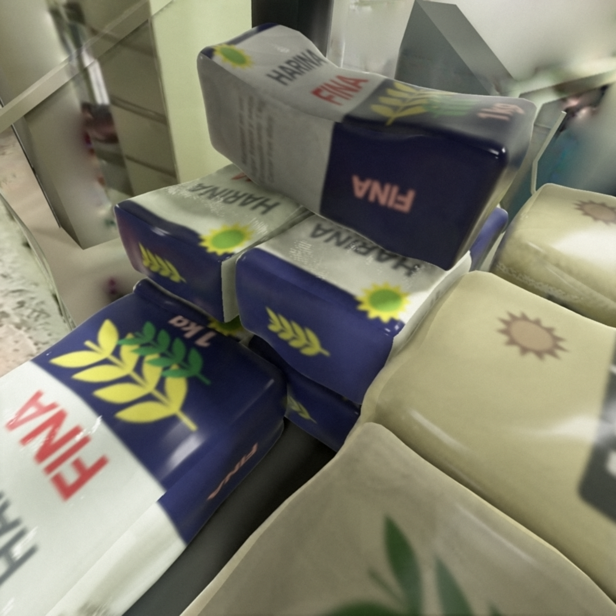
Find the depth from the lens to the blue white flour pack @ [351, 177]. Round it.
Around 0.17 meters
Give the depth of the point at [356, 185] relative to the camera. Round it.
Around 0.17 meters
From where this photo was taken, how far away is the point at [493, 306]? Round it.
Around 0.15 meters
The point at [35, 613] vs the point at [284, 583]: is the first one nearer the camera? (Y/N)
N
